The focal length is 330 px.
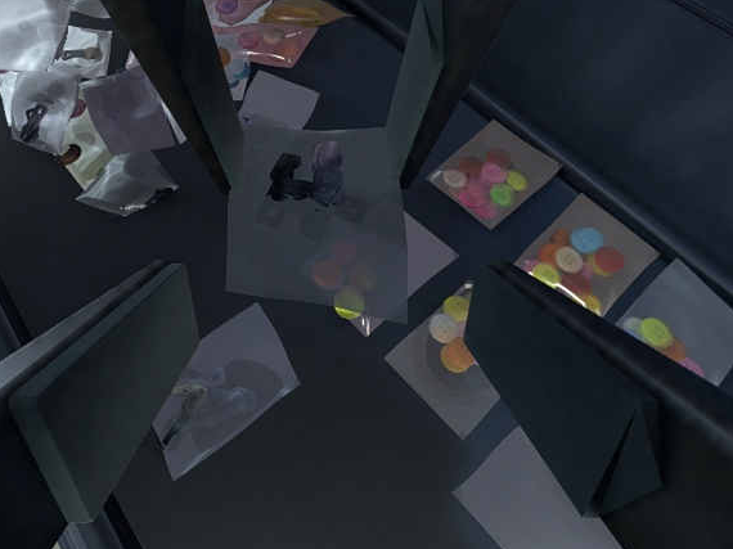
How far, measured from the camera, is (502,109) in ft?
0.787

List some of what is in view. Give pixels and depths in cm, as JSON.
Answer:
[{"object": "hardware packet", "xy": [283, 223], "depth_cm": 9.4}]

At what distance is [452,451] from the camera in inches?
6.10

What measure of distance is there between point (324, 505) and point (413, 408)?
0.057m

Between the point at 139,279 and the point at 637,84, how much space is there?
0.234 m

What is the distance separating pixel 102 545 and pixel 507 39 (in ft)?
1.070

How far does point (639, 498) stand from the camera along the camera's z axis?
0.043 meters

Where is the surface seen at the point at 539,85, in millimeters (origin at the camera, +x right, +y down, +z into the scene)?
(98, -111, 218)

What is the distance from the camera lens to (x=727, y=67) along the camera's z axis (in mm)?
163

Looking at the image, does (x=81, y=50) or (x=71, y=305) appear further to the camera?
(x=81, y=50)

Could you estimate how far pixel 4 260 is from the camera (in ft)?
0.506

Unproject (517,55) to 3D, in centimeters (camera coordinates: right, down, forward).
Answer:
(8.5, -12.8, 21.6)

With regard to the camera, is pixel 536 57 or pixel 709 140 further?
pixel 536 57

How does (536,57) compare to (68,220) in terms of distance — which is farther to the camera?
(536,57)

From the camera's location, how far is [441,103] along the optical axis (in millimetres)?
78

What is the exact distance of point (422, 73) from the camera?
77 mm

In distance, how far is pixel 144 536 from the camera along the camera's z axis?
12.2 centimetres
